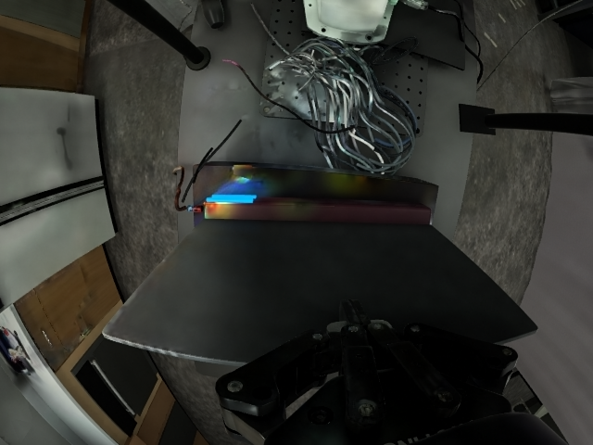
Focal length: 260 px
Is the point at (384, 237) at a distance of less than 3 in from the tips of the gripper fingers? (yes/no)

No.

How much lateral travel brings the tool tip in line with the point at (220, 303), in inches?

Left by 3.6 in.

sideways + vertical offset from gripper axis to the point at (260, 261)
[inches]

Left by 2.7 in, then up by 0.5 in.

